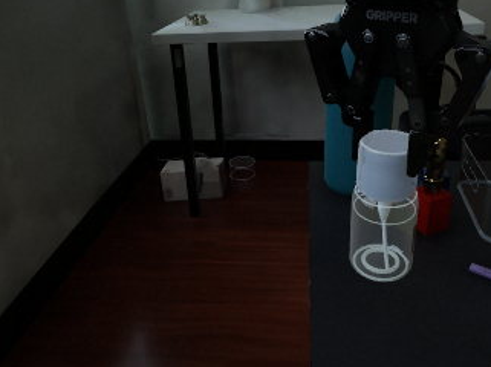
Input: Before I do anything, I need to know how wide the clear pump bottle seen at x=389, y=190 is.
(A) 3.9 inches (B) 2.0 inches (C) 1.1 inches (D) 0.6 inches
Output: B
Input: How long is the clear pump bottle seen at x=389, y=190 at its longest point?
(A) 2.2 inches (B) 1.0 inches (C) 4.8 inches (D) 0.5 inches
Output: C
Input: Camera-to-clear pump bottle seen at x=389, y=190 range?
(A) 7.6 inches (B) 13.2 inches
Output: B
